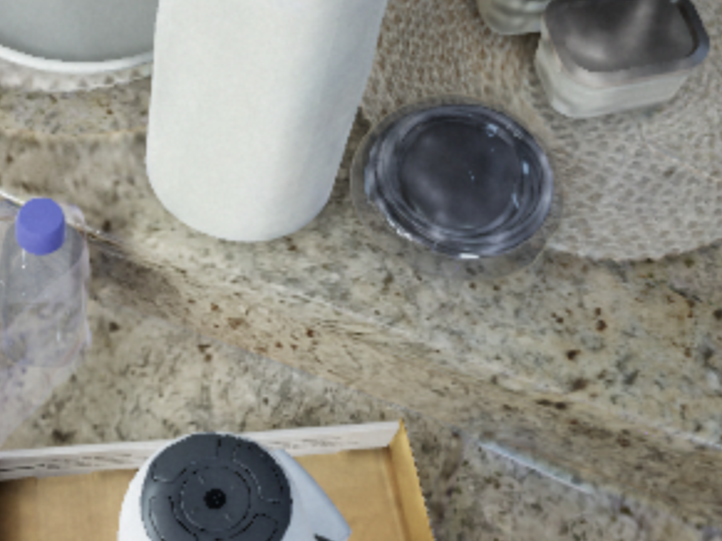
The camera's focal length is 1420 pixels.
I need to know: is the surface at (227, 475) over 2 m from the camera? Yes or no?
no
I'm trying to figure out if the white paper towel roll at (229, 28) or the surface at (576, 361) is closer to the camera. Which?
the white paper towel roll at (229, 28)
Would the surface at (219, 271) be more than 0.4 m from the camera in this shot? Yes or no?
yes
